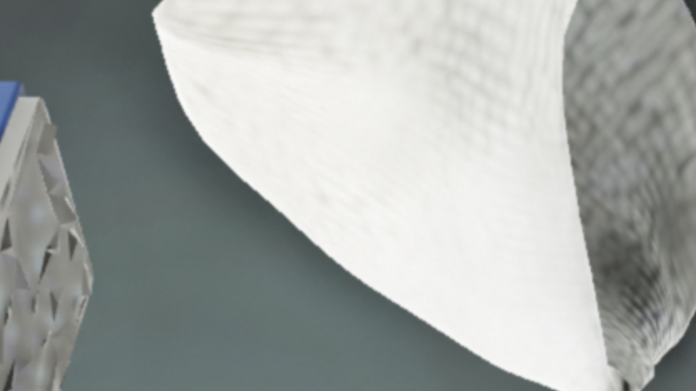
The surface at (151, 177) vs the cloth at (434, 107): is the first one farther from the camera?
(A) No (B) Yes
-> (B) Yes
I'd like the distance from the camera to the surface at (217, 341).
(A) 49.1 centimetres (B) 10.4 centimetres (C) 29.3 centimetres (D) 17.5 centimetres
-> (C) 29.3 centimetres
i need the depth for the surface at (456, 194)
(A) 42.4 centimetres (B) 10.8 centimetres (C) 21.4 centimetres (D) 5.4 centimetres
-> (C) 21.4 centimetres
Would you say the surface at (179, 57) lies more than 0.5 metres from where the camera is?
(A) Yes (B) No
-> (B) No
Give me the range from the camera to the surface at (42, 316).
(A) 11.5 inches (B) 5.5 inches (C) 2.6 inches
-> (B) 5.5 inches
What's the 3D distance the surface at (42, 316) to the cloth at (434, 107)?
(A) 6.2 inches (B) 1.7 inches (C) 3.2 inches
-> (C) 3.2 inches
